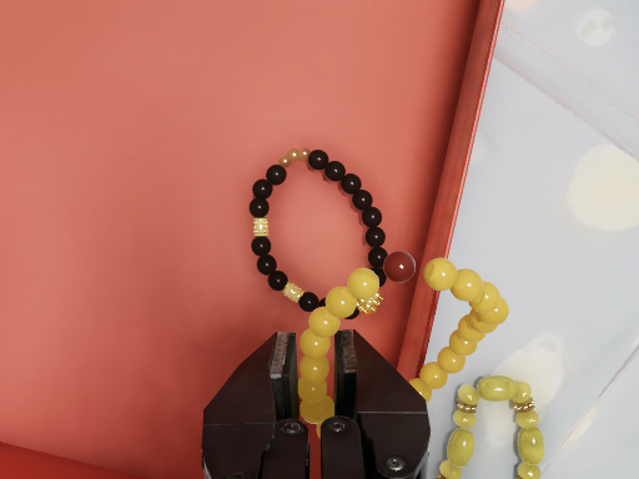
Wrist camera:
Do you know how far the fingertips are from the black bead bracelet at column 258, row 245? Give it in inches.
Something like 3.4 inches.
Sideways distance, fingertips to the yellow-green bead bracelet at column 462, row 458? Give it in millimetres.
Should be 57 millimetres right.
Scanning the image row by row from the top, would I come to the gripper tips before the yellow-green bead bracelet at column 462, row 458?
Yes.
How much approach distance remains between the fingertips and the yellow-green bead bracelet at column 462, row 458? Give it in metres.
About 0.054 metres, forward only.
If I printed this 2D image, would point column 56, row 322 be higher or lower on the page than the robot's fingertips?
In the 2D image, point column 56, row 322 appears higher than the robot's fingertips.
